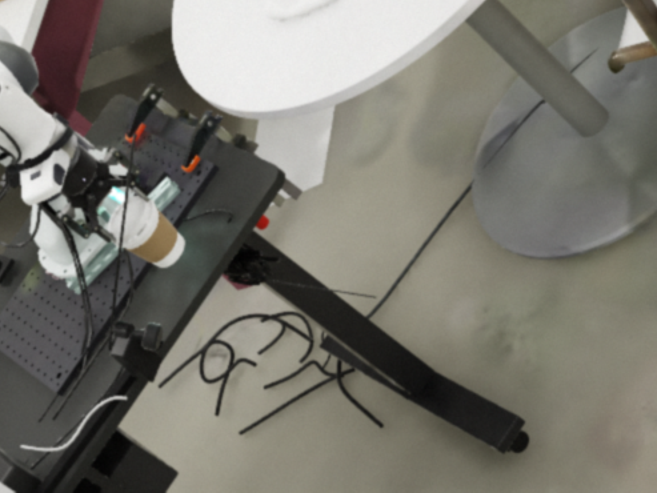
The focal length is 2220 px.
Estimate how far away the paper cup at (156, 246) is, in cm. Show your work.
Real size ≈ 6.6 cm
Opposite edges: (146, 259), (173, 226)
Size in pixels = sqrt((173 - 146)^2 + (259 - 226)^2) = 43 px
Distance = focal length * real size / size in pixels = 2220 * 6.6 / 43 = 340.7 cm
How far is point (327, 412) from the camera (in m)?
4.424
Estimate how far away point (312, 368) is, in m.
4.531
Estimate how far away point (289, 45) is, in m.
3.818
